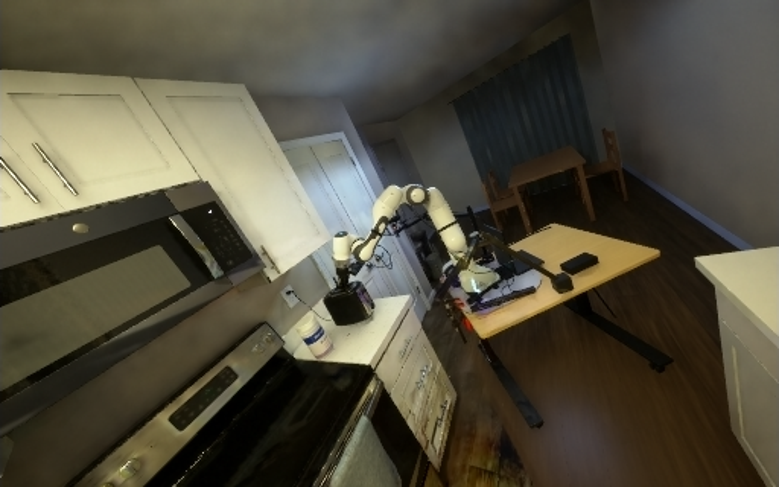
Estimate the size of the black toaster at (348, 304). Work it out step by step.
True size ≈ 24.2 cm
Opposite edges: (330, 315), (368, 293)
Size in the image = √((368 − 330)² + (315 − 293)²) = 44 px
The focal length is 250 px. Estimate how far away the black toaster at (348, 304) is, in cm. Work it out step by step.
Distance = focal length × true size ÷ size in the image = 250 × 24.2 ÷ 44 = 137.5 cm
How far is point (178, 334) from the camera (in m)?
1.091
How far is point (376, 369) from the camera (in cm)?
110.7
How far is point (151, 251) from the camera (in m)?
0.781
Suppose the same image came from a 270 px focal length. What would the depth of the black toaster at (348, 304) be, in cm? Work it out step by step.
Distance = focal length × true size ÷ size in the image = 270 × 24.2 ÷ 44 = 148.5 cm
